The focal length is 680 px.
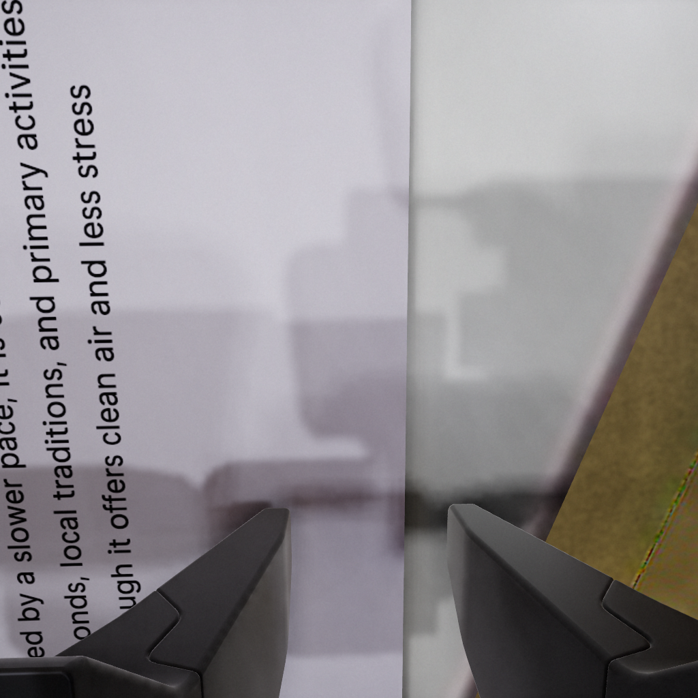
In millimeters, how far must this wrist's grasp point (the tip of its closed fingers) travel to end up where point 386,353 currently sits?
30

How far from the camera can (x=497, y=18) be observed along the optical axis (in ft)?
0.346

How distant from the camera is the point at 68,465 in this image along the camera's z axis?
0.372 feet

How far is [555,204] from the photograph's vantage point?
112mm

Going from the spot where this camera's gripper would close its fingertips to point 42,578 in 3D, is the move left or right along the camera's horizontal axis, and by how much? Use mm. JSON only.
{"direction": "left", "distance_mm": 56}

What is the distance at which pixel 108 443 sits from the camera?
11.3 centimetres

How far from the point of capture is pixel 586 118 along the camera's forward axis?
4.31 inches

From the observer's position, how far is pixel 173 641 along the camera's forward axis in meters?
0.063

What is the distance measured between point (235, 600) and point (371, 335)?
51 millimetres

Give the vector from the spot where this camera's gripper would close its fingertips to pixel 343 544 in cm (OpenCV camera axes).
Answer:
(-0.4, 0.3, 0.8)

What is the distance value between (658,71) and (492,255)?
0.126 feet

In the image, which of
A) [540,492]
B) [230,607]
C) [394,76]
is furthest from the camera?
[540,492]

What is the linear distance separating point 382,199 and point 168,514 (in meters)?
0.063

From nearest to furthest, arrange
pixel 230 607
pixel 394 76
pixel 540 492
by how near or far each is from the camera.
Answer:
pixel 230 607
pixel 394 76
pixel 540 492

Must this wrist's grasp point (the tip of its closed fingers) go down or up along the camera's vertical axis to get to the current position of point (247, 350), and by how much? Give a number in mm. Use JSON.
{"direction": "up", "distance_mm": 31}

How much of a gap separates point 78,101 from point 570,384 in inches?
3.60

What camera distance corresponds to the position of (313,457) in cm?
11.5

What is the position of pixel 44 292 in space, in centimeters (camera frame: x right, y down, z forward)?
(-4.8, -0.9, 10.7)

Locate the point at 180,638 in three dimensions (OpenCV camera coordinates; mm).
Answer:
(-16, 27, 64)

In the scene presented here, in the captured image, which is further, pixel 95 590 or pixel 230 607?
pixel 95 590

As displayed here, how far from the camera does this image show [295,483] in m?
0.116

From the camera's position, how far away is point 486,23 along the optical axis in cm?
10.6

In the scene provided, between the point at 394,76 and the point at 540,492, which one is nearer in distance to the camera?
the point at 394,76

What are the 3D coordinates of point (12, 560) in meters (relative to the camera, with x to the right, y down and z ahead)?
(-0.058, 0.036, 0.117)

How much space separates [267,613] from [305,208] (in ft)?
0.193
